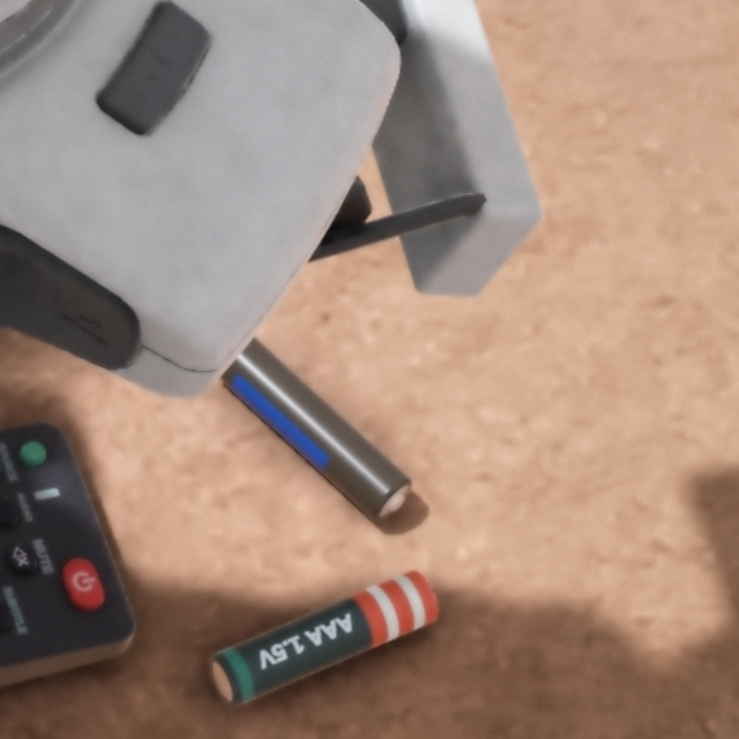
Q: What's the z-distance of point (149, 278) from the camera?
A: approximately 69.3 centimeters
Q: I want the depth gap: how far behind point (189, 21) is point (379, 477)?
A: approximately 22.7 centimeters
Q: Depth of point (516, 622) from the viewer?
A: approximately 93.6 centimeters
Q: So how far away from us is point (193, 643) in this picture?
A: approximately 92.4 centimeters
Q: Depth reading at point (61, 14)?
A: approximately 69.8 centimeters
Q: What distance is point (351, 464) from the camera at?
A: approximately 93.6 centimeters
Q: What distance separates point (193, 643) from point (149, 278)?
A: approximately 24.0 centimeters
